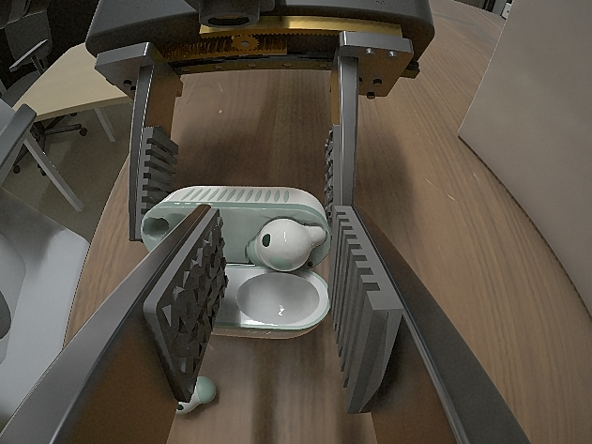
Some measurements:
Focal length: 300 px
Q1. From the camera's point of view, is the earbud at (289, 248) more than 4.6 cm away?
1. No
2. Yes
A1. 2. Yes

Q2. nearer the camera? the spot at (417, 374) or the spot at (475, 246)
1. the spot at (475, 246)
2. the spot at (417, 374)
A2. 2. the spot at (417, 374)

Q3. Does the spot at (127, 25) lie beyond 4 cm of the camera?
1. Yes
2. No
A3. 1. Yes

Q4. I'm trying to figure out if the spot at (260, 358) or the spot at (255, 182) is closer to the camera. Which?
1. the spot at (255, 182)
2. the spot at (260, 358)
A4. 2. the spot at (260, 358)

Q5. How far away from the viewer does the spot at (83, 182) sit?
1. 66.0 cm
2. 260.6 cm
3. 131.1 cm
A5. 3. 131.1 cm

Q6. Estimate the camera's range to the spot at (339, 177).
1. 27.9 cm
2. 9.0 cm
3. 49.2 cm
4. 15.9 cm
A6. 2. 9.0 cm

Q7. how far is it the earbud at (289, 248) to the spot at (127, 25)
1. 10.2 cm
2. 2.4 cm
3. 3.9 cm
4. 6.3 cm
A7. 1. 10.2 cm

